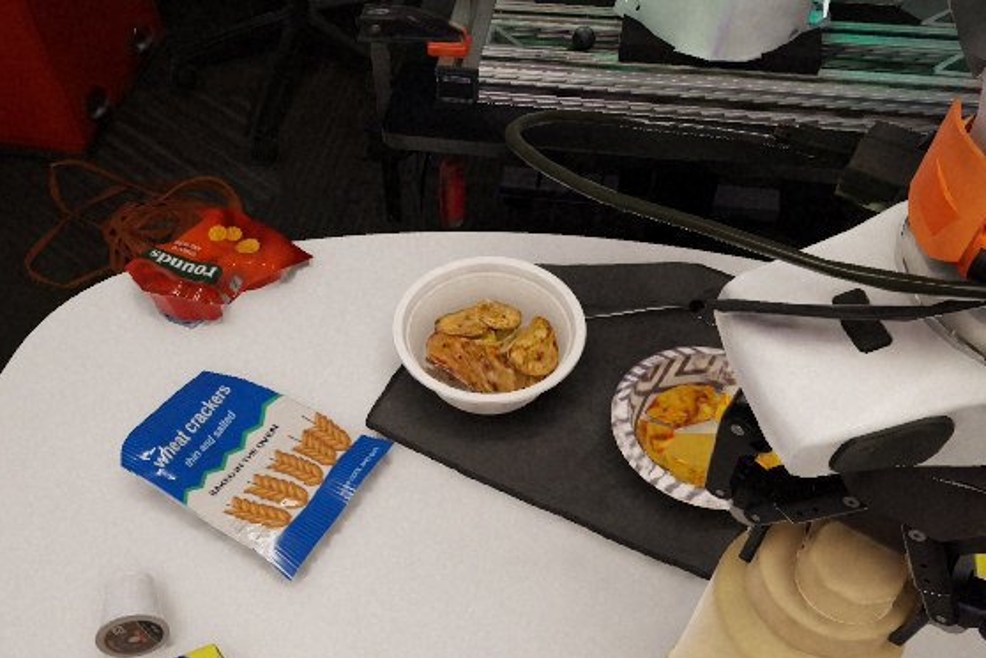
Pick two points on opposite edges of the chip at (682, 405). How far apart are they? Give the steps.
Real span ≈ 5.9 cm
Endpoints: (648, 414), (717, 397)
Span in the image = √((717 - 648)² + (414 - 397)²) = 71 px
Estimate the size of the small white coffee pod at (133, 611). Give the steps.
Real span ≈ 6.0 cm
Endpoints: (133, 571), (133, 657)
Span in the image = 657 - 571 = 86 px
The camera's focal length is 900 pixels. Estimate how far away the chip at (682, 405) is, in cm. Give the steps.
Depth = focal length × real span / span in the image = 900 × 5.9 / 71 = 74.8 cm
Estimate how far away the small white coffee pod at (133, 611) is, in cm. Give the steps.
Depth = focal length × real span / span in the image = 900 × 6.0 / 86 = 62.8 cm
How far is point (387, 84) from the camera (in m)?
0.869
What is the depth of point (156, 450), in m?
0.686
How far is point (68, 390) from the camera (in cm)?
79.0
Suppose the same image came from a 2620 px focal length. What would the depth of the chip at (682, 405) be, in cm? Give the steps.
Depth = focal length × real span / span in the image = 2620 × 5.9 / 71 = 217.7 cm
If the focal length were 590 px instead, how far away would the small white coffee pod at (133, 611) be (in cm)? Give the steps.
Depth = focal length × real span / span in the image = 590 × 6.0 / 86 = 41.2 cm
